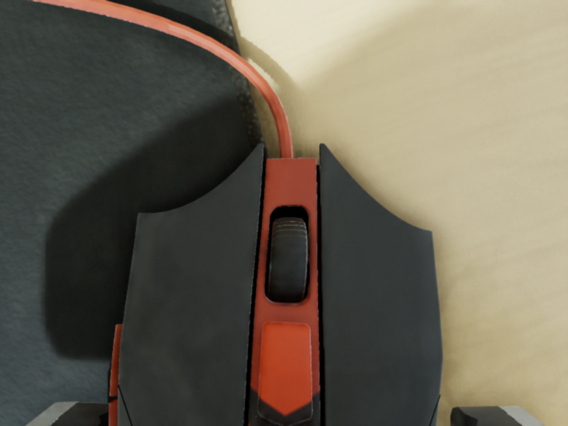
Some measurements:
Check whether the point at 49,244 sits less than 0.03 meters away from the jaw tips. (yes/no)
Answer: no
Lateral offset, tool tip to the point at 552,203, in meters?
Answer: It's 0.074 meters right.
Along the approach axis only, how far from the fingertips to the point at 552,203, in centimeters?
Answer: Approx. 1.1 centimeters.
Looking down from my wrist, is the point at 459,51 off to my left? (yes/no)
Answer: no
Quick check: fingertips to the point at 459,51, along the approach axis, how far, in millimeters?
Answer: Around 10 millimeters to go.
